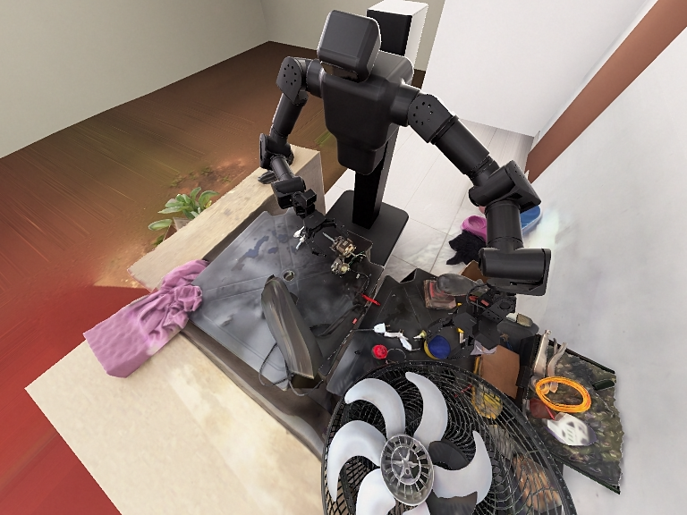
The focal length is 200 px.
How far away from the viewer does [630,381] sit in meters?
0.569

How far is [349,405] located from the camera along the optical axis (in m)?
0.588

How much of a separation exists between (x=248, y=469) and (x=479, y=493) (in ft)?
1.957

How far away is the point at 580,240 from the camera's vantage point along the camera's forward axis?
1.001 metres

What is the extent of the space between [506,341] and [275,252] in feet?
3.217

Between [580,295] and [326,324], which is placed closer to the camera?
[326,324]

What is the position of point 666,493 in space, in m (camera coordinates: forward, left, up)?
(0.426, -0.690, -0.505)

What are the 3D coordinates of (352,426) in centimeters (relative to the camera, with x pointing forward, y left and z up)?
(56.0, -2.6, -47.3)

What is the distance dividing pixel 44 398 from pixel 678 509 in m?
1.681

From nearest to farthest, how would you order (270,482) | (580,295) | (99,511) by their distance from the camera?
(270,482) < (580,295) < (99,511)

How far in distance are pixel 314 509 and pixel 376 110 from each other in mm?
1141

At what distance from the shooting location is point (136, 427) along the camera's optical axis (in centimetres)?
61.7

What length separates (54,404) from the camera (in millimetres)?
647

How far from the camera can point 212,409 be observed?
2.091 ft

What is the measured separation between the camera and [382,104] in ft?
1.967

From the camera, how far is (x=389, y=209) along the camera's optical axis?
5.140ft

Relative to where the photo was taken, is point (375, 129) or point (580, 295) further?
point (580, 295)
